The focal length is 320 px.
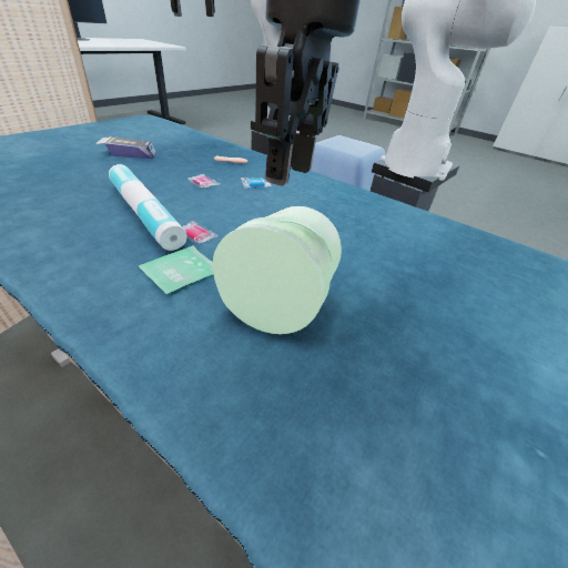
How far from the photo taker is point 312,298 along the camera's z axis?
1.181ft

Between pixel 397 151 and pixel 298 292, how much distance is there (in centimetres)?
66.5

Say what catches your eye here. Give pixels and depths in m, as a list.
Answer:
- red wrapped block [198,235]: 0.564 m
- light green bucket [312,222]: 0.404 m
- green flat packet [178,272]: 0.490 m

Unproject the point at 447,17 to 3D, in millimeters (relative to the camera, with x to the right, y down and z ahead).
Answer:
(336, -547, 661)

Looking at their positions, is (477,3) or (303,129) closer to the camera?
(303,129)

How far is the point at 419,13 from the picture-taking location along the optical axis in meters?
0.685

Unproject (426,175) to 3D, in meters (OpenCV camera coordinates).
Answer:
(0.371, -0.282, 0.839)

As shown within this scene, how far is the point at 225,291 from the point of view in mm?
409

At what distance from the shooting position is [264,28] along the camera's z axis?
0.951m

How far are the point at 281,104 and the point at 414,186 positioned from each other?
70.7cm

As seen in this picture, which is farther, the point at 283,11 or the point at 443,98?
the point at 443,98

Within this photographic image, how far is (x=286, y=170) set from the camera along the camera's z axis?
296mm

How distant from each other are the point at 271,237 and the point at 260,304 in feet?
0.299

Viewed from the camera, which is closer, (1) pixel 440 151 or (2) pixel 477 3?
(2) pixel 477 3

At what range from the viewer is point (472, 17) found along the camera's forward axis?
2.094 feet

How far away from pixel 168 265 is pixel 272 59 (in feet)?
1.143

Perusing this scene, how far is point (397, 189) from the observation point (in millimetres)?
873

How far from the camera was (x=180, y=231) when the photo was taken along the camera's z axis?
53.0 centimetres
